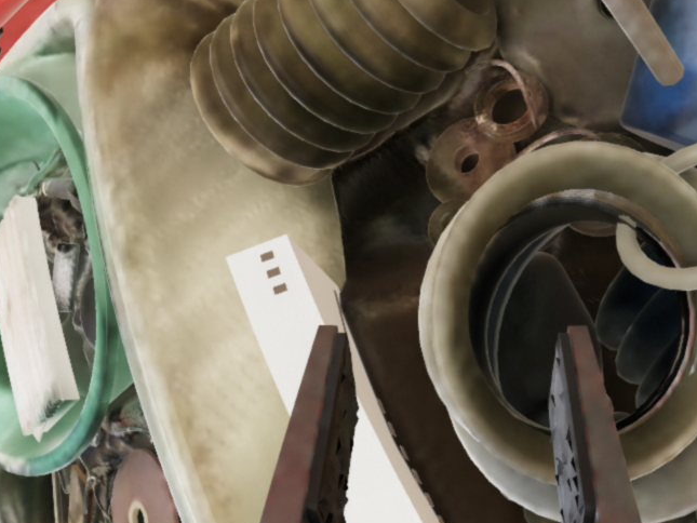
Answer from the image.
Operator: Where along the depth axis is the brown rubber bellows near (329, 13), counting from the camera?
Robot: 273 mm
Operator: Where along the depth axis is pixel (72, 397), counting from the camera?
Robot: 380 mm
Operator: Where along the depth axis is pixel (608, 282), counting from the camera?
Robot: 316 mm
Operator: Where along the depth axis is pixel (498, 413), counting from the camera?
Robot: 153 mm
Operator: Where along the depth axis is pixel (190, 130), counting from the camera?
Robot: 349 mm
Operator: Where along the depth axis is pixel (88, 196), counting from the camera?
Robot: 345 mm
